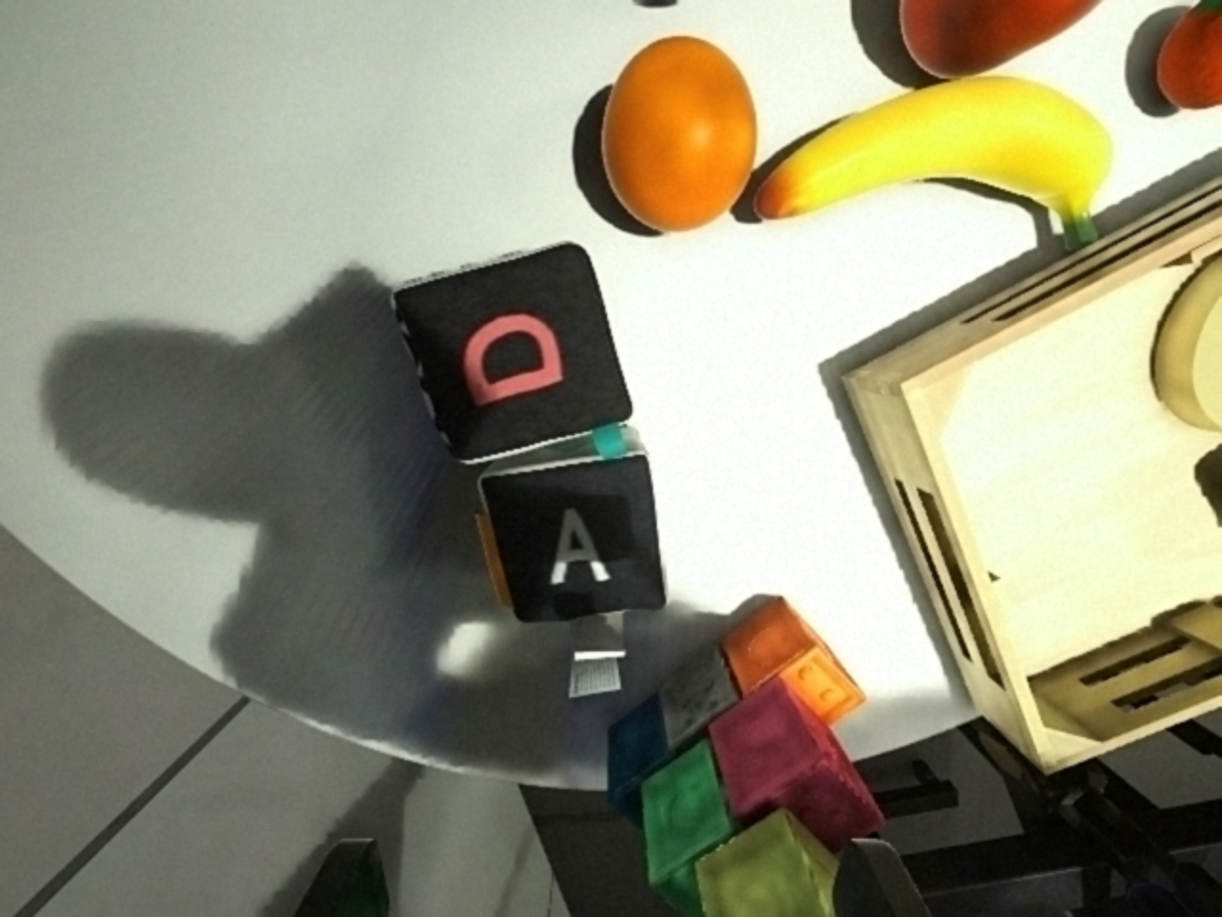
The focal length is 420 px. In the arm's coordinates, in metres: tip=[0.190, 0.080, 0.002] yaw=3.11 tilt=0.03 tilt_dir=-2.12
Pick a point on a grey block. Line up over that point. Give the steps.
Grey block: at (690, 698)
Going straight down, the gripper lands at: (607, 564)
Error right in the picture ~ 0.056 m
Error up in the picture ~ -0.128 m
Picture right, in the arm's axes = (cos(yaw), sin(yaw)) = (cos(3.11), sin(3.11)) = (-1.000, 0.032)
Picture up, in the arm's axes = (-sin(yaw), cos(yaw)) = (-0.032, -1.000)
Move = error right * picture right + error up * picture up = 0.056 * (-1.000, 0.032) + (-0.128) * (-0.032, -1.000) = (-0.052, 0.130) m
New position = tip + move = (0.190, 0.080) + (-0.052, 0.130) = (0.138, 0.210) m
Length of the move = sqrt((-0.052)**2 + 0.130**2) = 0.140 m
Already lined up (within 0.02 m)? 0.140 >= 0.02, so no
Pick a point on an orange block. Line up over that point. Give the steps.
Orange block: at (816, 675)
Going straight down, the gripper lands at: (607, 564)
Error right in the picture ~ 0.124 m
Error up in the picture ~ -0.090 m
Picture right, in the arm's axes = (cos(yaw), sin(yaw)) = (cos(3.11), sin(3.11)) = (-1.000, 0.032)
Picture up, in the arm's axes = (-sin(yaw), cos(yaw)) = (-0.032, -1.000)
Move = error right * picture right + error up * picture up = 0.124 * (-1.000, 0.032) + (-0.090) * (-0.032, -1.000) = (-0.121, 0.094) m
New position = tip + move = (0.190, 0.080) + (-0.121, 0.094) = (0.069, 0.174) m
Length of the move = sqrt((-0.121)**2 + 0.094**2) = 0.153 m
Already lined up (within 0.02 m)? 0.153 >= 0.02, so no
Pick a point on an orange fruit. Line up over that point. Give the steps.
Orange fruit: at (673, 167)
Going straight down, the gripper lands at: (607, 564)
Error right in the picture ~ 0.026 m
Error up in the picture ~ 0.165 m
Picture right, in the arm's axes = (cos(yaw), sin(yaw)) = (cos(3.11), sin(3.11)) = (-1.000, 0.032)
Picture up, in the arm's axes = (-sin(yaw), cos(yaw)) = (-0.032, -1.000)
Move = error right * picture right + error up * picture up = 0.026 * (-1.000, 0.032) + 0.165 * (-0.032, -1.000) = (-0.031, -0.164) m
New position = tip + move = (0.190, 0.080) + (-0.031, -0.164) = (0.159, -0.084) m
Length of the move = sqrt((-0.031)**2 + (-0.164)**2) = 0.167 m
Already lined up (within 0.02 m)? 0.167 >= 0.02, so no
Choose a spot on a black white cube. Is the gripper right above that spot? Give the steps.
Black white cube: at (480, 333)
Going straight down, the gripper lands at: (607, 564)
Error right in the picture ~ -0.050 m
Error up in the picture ~ 0.100 m
Picture right, in the arm's axes = (cos(yaw), sin(yaw)) = (cos(3.11), sin(3.11)) = (-1.000, 0.032)
Picture up, in the arm's axes = (-sin(yaw), cos(yaw)) = (-0.032, -1.000)
Move = error right * picture right + error up * picture up = -0.050 * (-1.000, 0.032) + 0.100 * (-0.032, -1.000) = (0.047, -0.102) m
New position = tip + move = (0.190, 0.080) + (0.047, -0.102) = (0.237, -0.022) m
Length of the move = sqrt(0.047**2 + (-0.102)**2) = 0.112 m
Lined up (within 0.02 m)? 0.112 >= 0.02, so no
